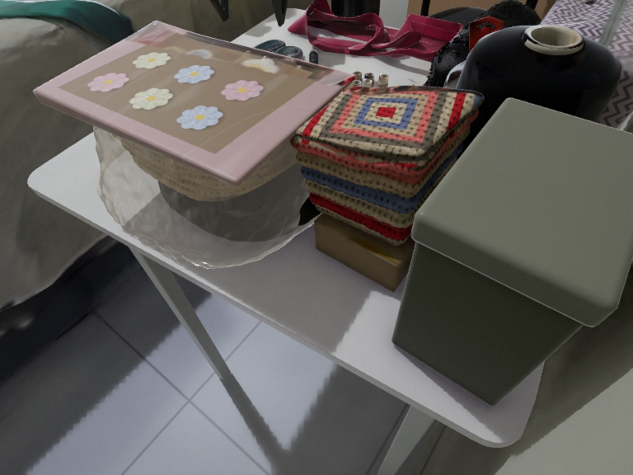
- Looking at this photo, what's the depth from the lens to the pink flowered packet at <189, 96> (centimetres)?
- Estimated at 33.7 cm.
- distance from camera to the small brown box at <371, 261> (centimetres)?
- Around 34.3 cm.
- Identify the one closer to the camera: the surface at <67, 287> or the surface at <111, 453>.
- That would be the surface at <111, 453>.
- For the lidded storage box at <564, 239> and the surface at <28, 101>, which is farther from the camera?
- The farther one is the surface at <28, 101>.
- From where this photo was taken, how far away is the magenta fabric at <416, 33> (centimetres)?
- Approximately 62.8 cm.
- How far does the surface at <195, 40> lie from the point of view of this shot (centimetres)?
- The depth is 40.8 cm.
